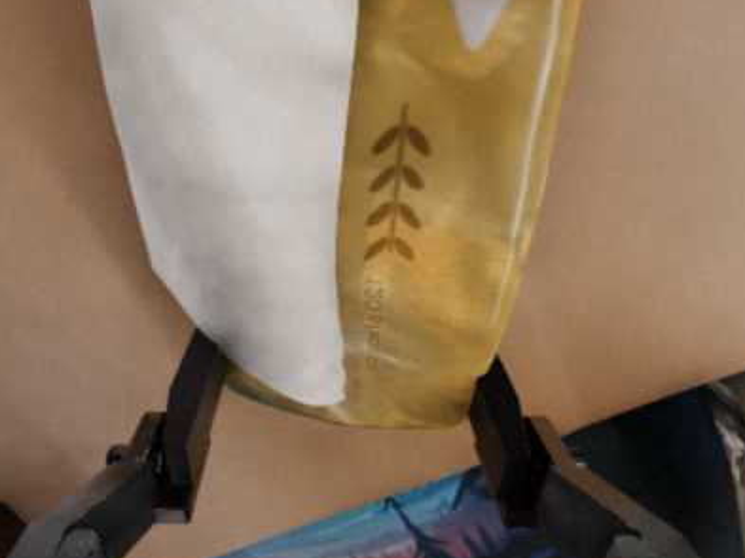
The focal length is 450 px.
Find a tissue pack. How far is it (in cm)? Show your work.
Location: (289, 118)
Opposite edges: (104, 84), (553, 141)
Span in the image = √((553 − 104)² + (141 − 84)²) = 453 px
Physical span ≈ 9.4 cm
Depth = focal length × physical span ÷ span in the image = 450 × 9.4 ÷ 453 = 9.3 cm
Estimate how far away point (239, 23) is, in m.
0.081
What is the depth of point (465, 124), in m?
0.094
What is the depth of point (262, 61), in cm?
8.4
